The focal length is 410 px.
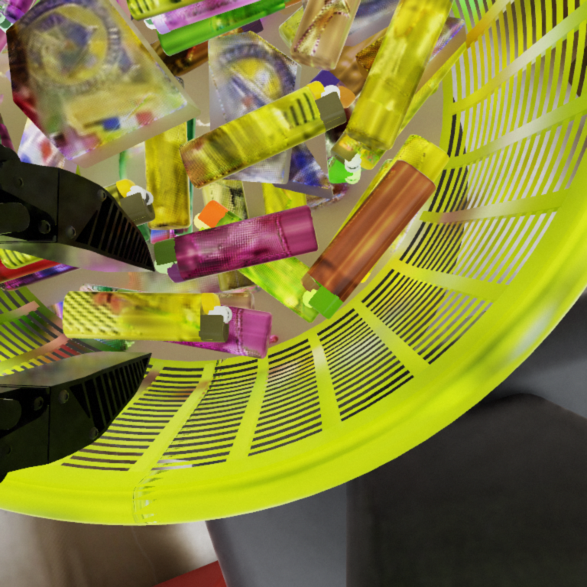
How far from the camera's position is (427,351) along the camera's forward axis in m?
0.134

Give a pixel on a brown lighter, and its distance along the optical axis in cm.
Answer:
[351, 267], 17.9 cm

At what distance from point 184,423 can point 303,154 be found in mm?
134

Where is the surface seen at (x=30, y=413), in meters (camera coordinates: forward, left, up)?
(0.114, 0.074, -0.034)

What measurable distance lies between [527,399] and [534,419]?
0.142 ft

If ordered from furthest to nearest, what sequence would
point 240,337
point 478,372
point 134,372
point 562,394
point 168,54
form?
point 562,394
point 168,54
point 240,337
point 134,372
point 478,372

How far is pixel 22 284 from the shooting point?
21.4cm

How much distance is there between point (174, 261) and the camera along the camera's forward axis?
19.0 cm

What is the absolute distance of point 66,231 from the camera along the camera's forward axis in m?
0.121

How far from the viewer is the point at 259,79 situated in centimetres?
19.3

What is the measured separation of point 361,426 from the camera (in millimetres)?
118

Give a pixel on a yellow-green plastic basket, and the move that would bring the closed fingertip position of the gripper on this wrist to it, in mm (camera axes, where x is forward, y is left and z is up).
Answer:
[356, 437], offset (-63, -93, -33)

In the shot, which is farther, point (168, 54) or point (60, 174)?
point (168, 54)

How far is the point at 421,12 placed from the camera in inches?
6.70

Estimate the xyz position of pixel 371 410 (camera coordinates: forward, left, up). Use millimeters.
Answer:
(125, -24, -36)

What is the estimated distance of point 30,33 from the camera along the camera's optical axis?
197 millimetres

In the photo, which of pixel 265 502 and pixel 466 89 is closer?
pixel 265 502

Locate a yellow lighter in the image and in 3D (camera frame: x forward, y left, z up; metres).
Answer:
(94, 315), at (0.182, 0.090, -0.010)

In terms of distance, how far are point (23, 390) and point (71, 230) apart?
4.8 cm

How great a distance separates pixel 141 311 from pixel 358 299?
0.104 m
